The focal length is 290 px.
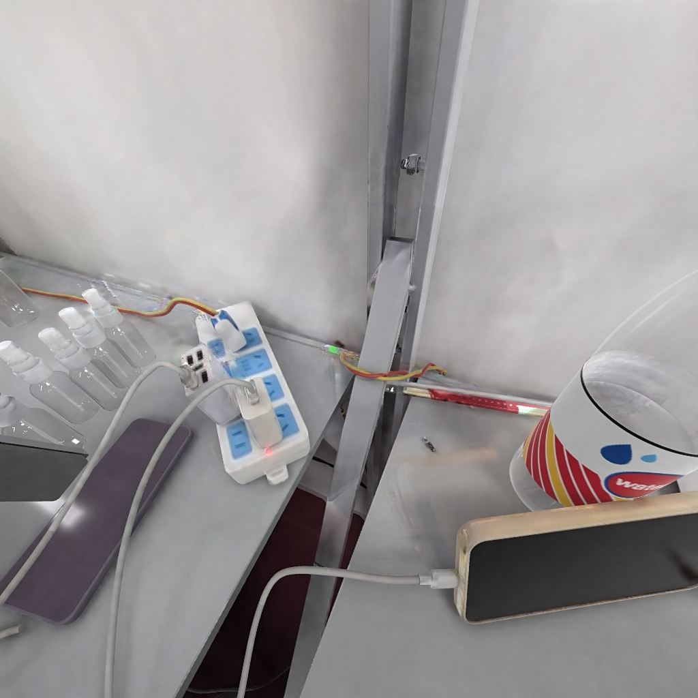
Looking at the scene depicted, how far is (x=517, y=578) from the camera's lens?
16.8cm

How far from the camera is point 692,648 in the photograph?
17.1 cm

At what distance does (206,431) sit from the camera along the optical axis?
0.29m

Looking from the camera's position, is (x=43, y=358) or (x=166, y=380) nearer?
(x=166, y=380)

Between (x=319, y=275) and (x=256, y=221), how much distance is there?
86 mm

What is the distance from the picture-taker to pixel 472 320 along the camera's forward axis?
0.28 metres

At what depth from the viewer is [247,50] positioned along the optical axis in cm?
21.0

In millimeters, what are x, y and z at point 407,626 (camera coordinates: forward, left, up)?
(183, -37, -176)

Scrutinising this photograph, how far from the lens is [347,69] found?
7.61 inches

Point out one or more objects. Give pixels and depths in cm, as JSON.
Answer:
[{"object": "white cable", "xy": [124, 546], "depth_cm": 17.9}, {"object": "small spray bottle", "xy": [69, 405], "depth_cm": 28.6}]

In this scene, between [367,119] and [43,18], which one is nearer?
[367,119]

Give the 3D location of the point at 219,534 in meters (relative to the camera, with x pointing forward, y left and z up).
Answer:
(0.228, 0.102, -0.146)

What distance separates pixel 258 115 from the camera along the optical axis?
237 millimetres

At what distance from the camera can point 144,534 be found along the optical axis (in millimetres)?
230

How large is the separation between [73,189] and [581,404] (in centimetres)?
62.2

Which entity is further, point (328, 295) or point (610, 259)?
point (328, 295)

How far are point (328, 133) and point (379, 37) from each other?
0.08 m

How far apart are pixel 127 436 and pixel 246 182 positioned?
0.903 ft
